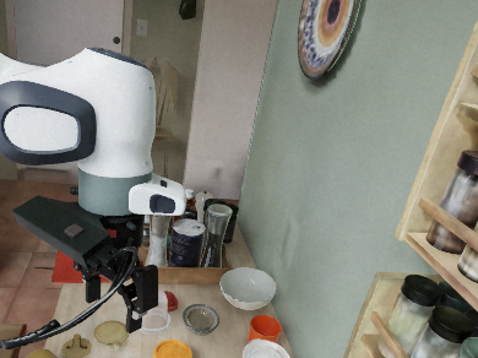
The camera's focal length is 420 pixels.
[request] Find the true width of the white bowl seen at x=246, y=281.
[reply] My estimate is 14.2 centimeters.
[request] From this vantage point, how far off is the white bowl seen at x=246, y=281?
[reply] Its depth is about 113.7 centimeters.
